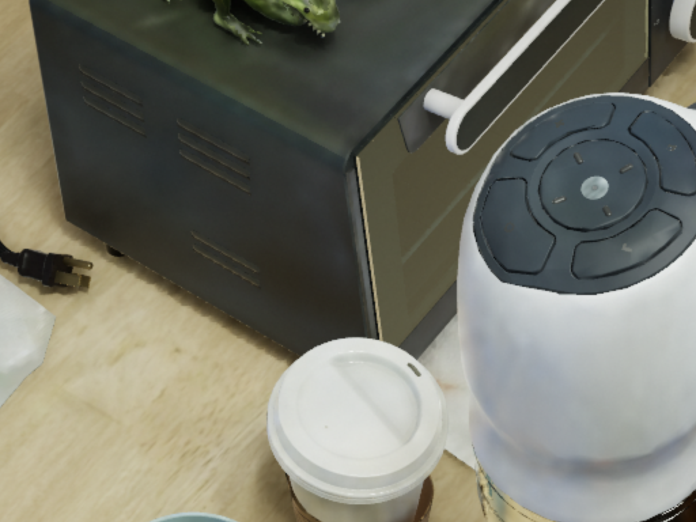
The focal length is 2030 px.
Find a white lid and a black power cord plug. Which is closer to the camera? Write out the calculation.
White lid: at (400, 411), depth ≈ 100.2 cm
Black power cord plug: at (60, 263), depth ≈ 118.5 cm
Comparison: 100.2 < 118.5
Closer to the camera: white lid
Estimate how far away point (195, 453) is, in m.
1.13
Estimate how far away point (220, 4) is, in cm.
102.5
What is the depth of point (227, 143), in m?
1.04
